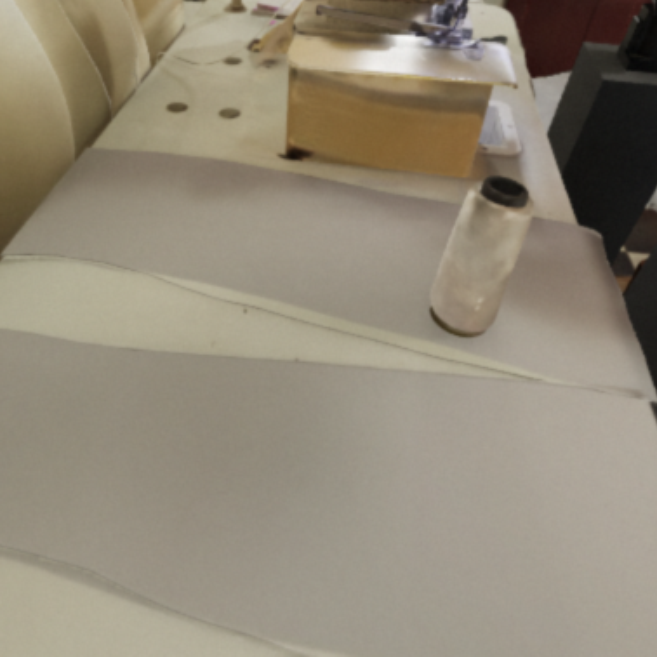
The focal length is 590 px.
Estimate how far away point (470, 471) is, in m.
0.360
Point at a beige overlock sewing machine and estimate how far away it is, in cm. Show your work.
Pixel: (424, 75)
Opposite edges: (288, 83), (517, 83)
Size in the image = 517 - 288 = 229 px
Real size ~ 21.2 cm
Distance = focal length * real size / size in the image = 590 * 21.2 / 229 = 54.6 cm
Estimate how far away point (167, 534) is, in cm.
32.6
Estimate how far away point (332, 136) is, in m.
0.605
